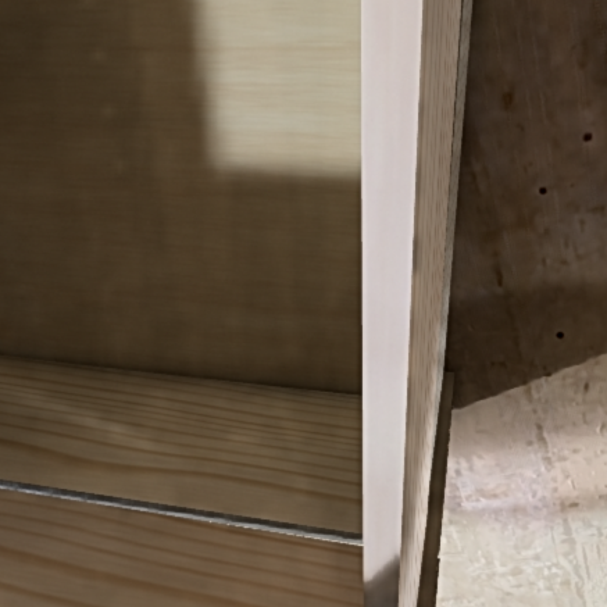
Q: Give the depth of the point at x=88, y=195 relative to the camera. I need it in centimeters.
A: 35.0 centimeters.
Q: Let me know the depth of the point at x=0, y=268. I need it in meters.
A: 0.395 meters.
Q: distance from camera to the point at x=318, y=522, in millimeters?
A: 265 millimeters.
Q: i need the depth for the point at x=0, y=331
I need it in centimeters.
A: 42.0 centimeters.
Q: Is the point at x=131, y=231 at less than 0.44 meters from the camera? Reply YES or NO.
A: YES.
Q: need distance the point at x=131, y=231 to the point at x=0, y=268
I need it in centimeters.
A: 10.5 centimeters.
